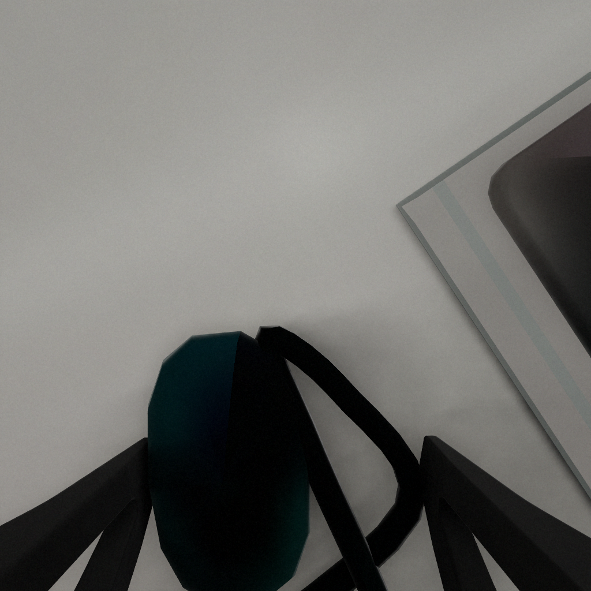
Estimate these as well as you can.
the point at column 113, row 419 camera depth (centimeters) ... 13
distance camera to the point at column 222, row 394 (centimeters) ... 9
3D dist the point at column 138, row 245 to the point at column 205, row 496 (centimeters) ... 8
